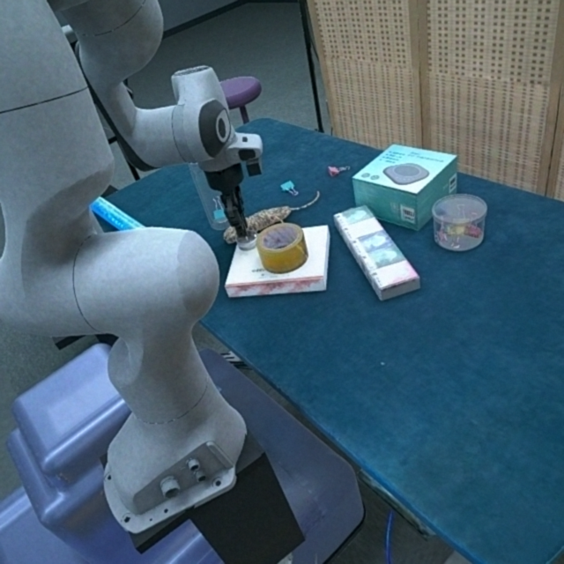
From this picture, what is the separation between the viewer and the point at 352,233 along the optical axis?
1039 mm

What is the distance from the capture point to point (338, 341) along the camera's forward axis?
2.821 ft

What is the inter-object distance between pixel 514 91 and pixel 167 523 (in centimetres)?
148.3

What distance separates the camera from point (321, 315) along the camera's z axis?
91.8 centimetres

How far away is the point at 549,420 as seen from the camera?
669mm

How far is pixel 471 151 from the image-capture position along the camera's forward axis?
1.705 metres

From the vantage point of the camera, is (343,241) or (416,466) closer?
(416,466)

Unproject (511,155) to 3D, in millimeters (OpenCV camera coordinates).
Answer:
(753, -415, 1595)

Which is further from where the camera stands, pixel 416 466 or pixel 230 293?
pixel 230 293

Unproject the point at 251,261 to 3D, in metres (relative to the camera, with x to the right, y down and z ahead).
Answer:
(-0.065, -0.044, 1.040)

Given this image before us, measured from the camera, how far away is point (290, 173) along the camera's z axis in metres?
1.361

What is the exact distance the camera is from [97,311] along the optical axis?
0.488 meters

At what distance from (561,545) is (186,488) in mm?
472

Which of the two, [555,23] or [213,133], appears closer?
[213,133]

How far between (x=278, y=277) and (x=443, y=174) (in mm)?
422

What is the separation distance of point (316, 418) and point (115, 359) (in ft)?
1.073

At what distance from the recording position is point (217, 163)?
2.998 ft
